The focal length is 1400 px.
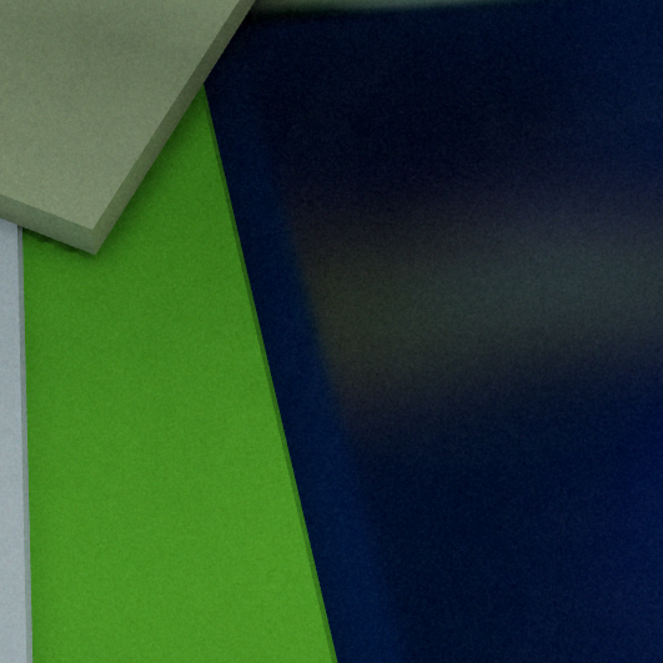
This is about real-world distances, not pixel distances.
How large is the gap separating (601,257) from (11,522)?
11.2 centimetres

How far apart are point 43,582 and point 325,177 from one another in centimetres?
8.9

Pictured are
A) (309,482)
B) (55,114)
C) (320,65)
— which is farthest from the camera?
(320,65)

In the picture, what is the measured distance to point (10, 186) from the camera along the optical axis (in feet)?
0.769

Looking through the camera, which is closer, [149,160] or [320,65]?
[149,160]

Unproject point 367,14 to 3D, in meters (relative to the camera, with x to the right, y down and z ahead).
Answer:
(0.007, -0.064, 0.279)

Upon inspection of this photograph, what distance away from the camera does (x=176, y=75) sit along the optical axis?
25.3 centimetres

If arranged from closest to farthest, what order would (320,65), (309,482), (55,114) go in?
(309,482) → (55,114) → (320,65)

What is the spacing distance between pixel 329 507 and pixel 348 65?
0.094 m

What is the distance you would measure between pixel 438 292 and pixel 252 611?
67mm

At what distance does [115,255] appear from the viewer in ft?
0.780

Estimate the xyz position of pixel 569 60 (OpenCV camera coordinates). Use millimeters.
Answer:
(48, -55, 278)

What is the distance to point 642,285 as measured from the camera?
24.9cm

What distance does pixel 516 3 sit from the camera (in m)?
0.286

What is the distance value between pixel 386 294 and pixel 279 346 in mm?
22

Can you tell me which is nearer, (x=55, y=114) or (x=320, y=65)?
(x=55, y=114)

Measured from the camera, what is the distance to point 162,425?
221 mm

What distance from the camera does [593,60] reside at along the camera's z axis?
0.279 m

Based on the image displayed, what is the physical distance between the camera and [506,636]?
0.211 metres

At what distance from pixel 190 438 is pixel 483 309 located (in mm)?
57

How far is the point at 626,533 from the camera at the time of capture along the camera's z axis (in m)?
0.222

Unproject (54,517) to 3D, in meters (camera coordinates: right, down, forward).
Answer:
(-0.040, 0.027, 0.211)
